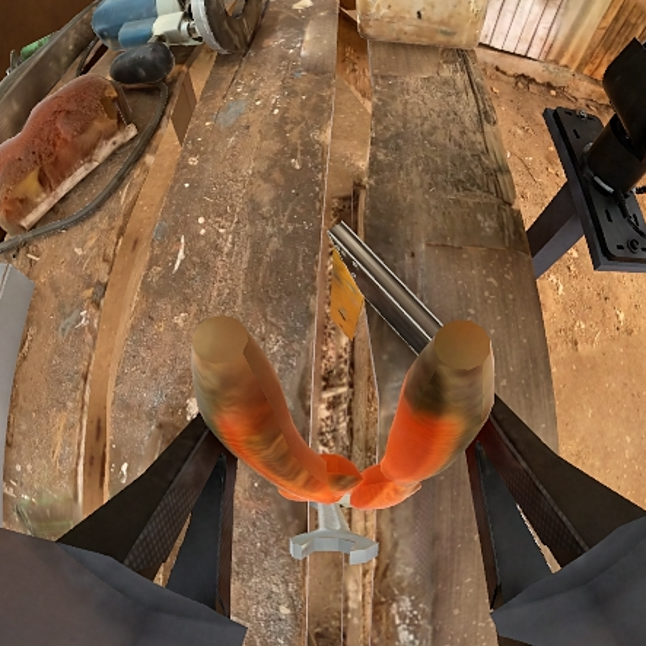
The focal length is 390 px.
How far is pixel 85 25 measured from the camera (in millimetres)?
379

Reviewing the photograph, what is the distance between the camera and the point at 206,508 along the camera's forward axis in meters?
0.091

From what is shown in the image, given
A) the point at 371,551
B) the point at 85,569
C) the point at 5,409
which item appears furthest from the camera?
the point at 5,409

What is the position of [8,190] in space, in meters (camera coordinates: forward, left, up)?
(0.271, 0.304, 0.108)

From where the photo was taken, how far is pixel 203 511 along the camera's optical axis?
0.091 m

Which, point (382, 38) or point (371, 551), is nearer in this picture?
point (371, 551)

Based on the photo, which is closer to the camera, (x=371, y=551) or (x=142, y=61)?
(x=371, y=551)

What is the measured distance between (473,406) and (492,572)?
0.053 meters

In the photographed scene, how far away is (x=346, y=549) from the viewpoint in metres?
0.222

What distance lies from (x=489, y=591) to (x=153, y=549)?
82mm

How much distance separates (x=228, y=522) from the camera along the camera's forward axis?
0.094 metres

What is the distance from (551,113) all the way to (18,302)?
582 mm

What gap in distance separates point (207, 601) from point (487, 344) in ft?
0.296

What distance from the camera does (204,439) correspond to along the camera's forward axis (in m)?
0.085

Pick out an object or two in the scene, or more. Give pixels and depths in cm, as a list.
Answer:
- dark power cord (118, 178): 32.1 cm
- plastic container (452, 16): 34.0 cm
- orange pliers (248, 419): 7.3 cm
- blue electric router (172, 16): 31.4 cm

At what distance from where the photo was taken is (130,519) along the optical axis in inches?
2.30

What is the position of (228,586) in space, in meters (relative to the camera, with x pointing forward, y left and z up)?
(0.087, 0.026, -0.072)

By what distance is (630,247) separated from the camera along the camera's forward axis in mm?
274
